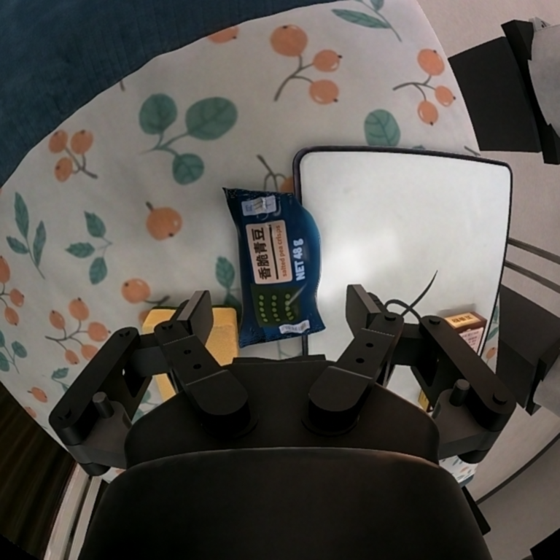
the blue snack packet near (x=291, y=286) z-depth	18cm
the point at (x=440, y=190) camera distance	20cm
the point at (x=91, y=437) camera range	6cm
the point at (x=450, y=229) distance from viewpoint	21cm
